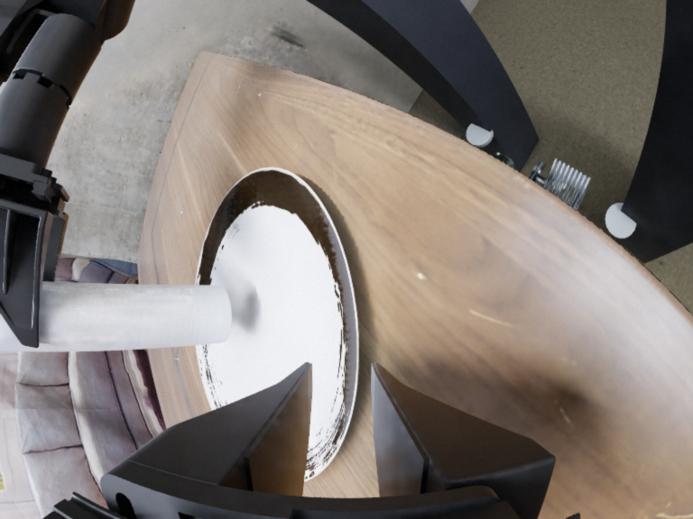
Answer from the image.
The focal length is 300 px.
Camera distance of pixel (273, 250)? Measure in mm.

231 millimetres.

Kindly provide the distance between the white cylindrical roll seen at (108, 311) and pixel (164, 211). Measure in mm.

530 millimetres.

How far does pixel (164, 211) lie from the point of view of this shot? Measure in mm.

587 millimetres.

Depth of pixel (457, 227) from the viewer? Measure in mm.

131 millimetres.

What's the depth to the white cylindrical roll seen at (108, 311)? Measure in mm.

145 millimetres.

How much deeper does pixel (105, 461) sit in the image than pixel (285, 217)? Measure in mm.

159 millimetres.

